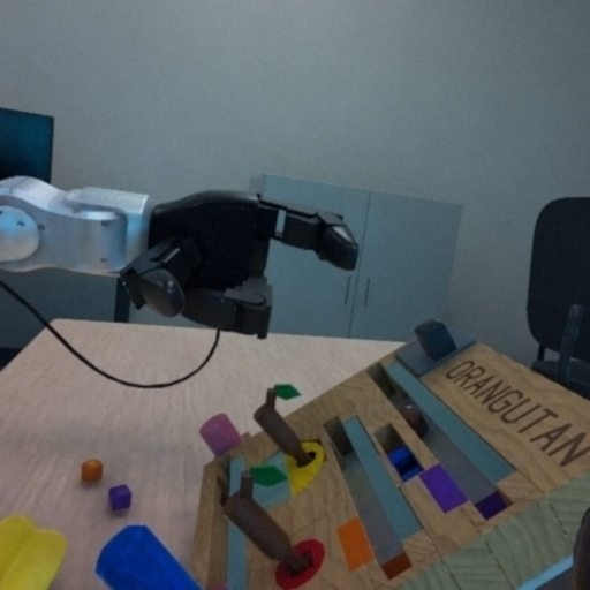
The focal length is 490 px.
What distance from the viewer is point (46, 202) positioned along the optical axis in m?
0.314

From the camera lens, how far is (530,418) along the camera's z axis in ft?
0.627

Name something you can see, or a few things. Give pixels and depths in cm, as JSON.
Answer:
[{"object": "small purple block", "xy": [123, 494], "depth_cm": 35.8}, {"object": "twig", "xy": [248, 521], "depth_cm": 17.7}]

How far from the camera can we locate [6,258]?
0.317m

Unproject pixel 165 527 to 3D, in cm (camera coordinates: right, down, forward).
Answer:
(-9.3, 16.7, 34.9)

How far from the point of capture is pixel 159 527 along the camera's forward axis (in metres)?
0.349

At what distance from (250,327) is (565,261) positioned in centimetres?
170.4

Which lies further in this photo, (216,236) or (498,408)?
(216,236)

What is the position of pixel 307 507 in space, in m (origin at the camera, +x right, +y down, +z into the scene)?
(0.005, 0.095, 0.217)

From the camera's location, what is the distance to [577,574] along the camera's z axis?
0.232ft

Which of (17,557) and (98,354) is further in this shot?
(98,354)

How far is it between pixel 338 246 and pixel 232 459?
0.147 metres

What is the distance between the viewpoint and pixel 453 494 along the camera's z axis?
17.7 cm

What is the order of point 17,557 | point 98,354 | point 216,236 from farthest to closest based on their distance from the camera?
point 98,354 > point 216,236 > point 17,557

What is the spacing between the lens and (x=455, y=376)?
0.248m

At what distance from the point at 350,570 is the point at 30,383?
1.713 ft

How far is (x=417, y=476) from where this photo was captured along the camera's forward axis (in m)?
0.196

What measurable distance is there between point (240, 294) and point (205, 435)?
0.095 metres
